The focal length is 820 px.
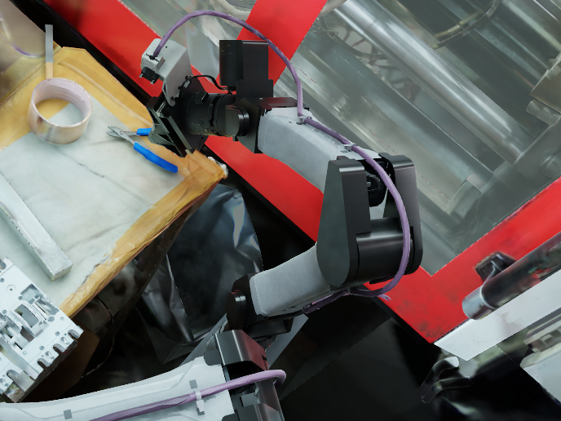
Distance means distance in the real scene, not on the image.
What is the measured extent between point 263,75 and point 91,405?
21.72 inches

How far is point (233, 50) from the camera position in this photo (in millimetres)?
1040

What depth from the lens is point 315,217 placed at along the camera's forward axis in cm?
128.5

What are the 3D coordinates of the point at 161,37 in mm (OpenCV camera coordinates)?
(-180, -262, 1241)

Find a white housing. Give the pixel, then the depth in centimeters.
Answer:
(8,282), 97.9 centimeters

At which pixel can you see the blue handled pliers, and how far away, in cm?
(167, 166), 125.8 cm

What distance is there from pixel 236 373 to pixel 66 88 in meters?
0.683

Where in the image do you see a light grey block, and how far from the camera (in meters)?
[6, 197], 1.116 meters

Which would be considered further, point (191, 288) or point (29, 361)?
point (191, 288)

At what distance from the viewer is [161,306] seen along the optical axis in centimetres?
170.8

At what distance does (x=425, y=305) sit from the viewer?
1262 millimetres

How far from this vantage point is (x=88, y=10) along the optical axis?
4.249 ft

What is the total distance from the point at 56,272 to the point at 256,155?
36.1cm

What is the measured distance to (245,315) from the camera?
1050 mm

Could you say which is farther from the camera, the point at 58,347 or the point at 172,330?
the point at 172,330

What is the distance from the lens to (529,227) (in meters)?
1.052

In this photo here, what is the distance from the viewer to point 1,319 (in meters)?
0.973

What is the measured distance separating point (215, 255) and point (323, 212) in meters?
1.139

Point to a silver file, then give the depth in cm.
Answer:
[50, 68], 125.9 cm

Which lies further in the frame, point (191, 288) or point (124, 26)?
point (191, 288)

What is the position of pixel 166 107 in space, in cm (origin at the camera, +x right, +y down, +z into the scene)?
(-15.1, -13.7, 108.9)

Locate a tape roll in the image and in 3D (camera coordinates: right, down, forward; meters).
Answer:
(37, 127), at (-0.353, -0.120, 1.191)
